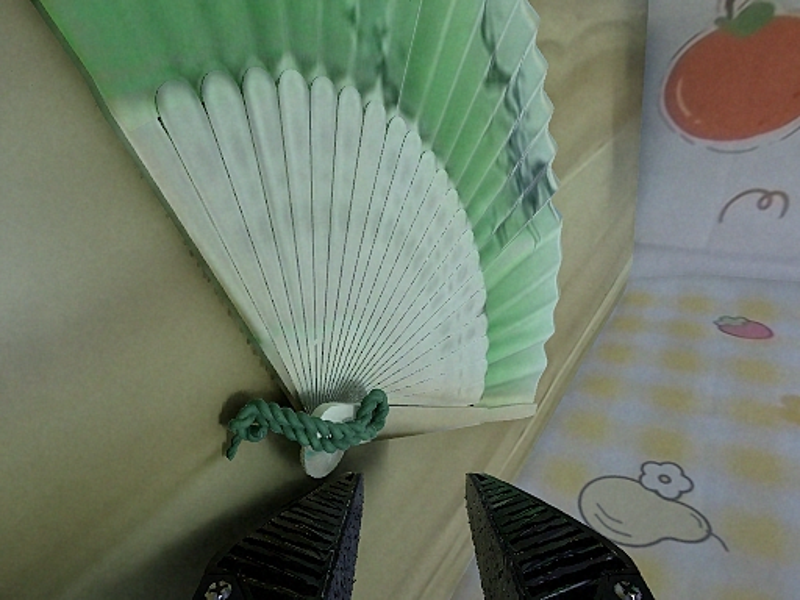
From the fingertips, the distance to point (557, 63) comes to 216 mm.
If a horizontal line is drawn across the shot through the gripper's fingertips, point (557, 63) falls above it.
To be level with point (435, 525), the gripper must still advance 50 mm.
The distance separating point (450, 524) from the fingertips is 91 mm.
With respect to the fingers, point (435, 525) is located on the right.
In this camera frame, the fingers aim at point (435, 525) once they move down.
